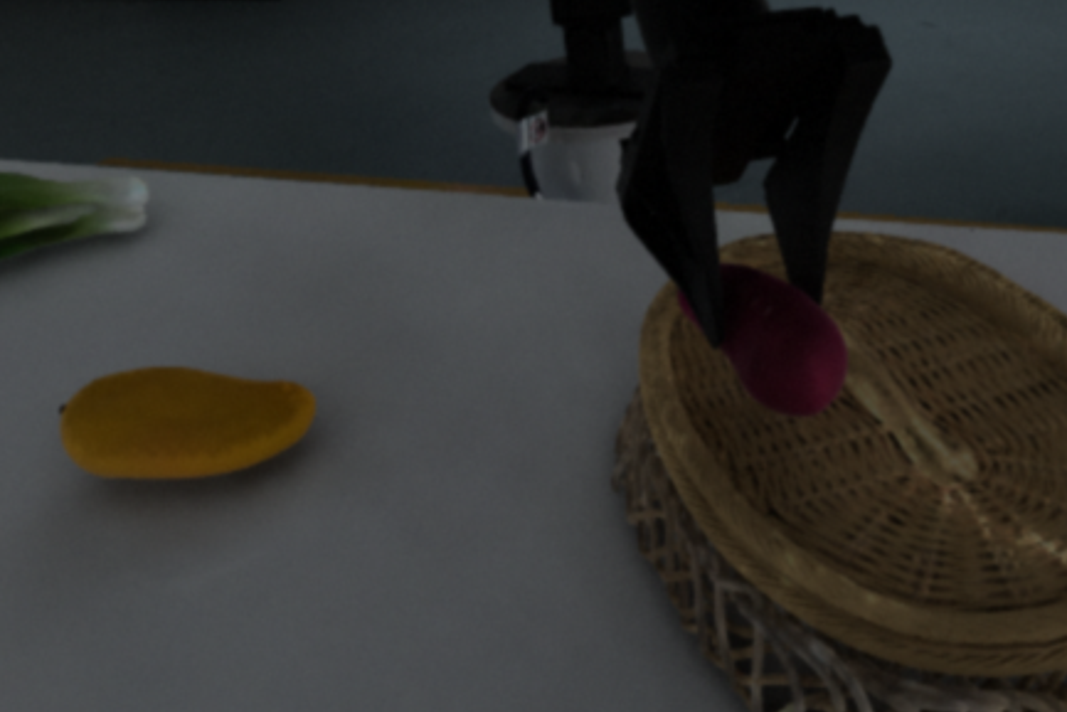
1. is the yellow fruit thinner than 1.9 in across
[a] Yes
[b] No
b
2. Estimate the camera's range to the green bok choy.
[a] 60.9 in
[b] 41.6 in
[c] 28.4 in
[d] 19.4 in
c
